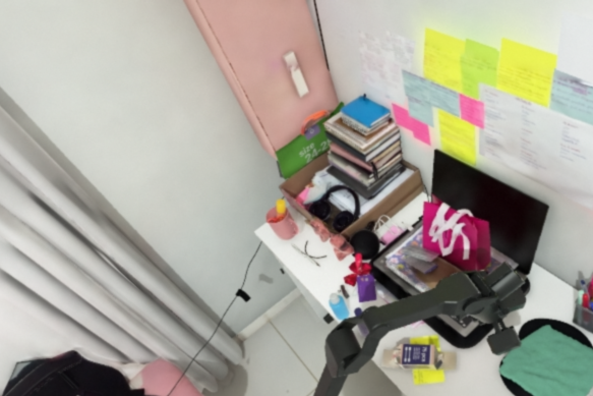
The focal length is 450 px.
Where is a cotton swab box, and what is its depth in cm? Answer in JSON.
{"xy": [422, 356], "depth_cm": 111.8}
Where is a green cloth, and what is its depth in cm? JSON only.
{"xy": [564, 387], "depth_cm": 103.0}
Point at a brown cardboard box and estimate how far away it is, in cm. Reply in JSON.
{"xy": [397, 204], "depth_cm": 147.5}
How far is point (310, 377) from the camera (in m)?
2.05
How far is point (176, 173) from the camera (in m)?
1.58
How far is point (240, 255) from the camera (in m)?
1.95
